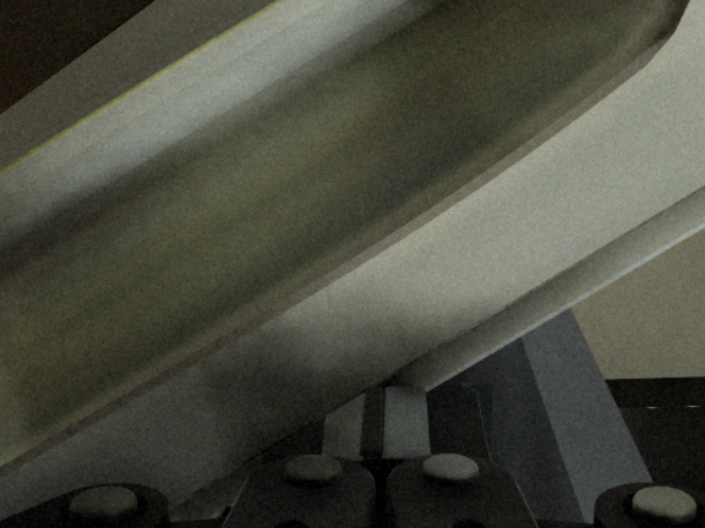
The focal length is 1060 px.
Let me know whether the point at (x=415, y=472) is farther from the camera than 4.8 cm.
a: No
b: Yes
b
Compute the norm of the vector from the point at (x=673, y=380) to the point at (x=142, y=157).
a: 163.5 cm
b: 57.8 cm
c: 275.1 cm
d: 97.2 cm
d
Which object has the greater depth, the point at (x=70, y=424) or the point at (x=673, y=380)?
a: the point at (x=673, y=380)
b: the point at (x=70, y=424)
a
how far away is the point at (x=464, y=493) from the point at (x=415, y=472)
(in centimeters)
0.6 cm
